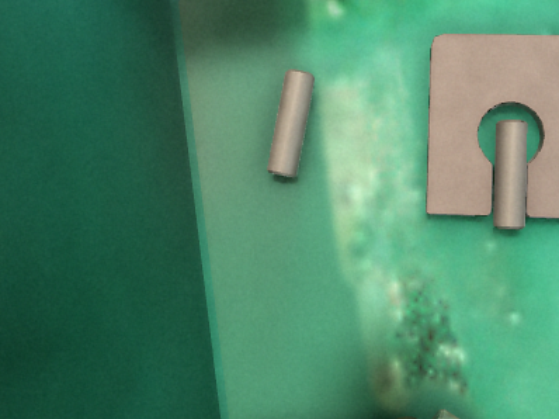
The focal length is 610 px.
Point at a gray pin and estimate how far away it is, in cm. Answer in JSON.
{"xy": [504, 196], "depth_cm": 18.3}
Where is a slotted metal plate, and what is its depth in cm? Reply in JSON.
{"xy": [555, 92], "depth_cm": 18.6}
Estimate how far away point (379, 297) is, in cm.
19.4
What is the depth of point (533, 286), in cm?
19.1
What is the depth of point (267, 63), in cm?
19.9
